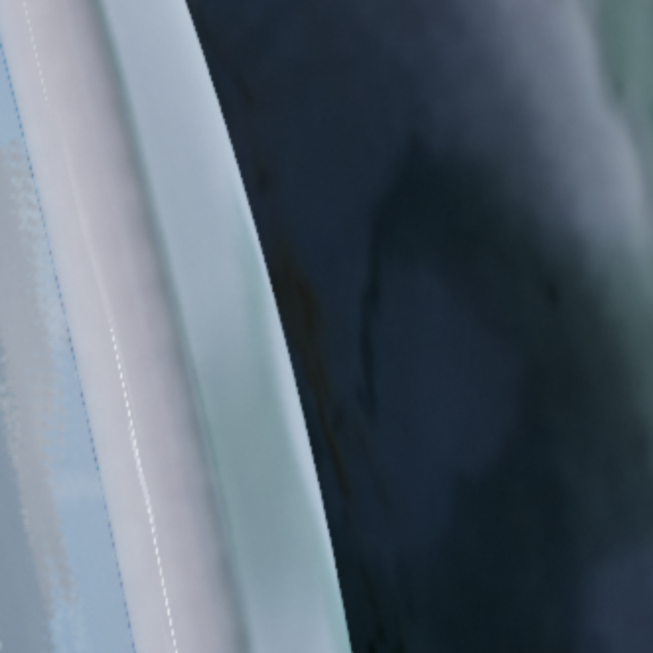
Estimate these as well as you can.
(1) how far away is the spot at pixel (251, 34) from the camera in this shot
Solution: 140 millimeters
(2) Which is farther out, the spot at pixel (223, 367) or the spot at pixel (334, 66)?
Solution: the spot at pixel (334, 66)
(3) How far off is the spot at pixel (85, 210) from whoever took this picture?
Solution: 61 millimeters
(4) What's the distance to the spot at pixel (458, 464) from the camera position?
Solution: 128 millimeters
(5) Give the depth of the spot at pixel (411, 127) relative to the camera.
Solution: 122 millimeters
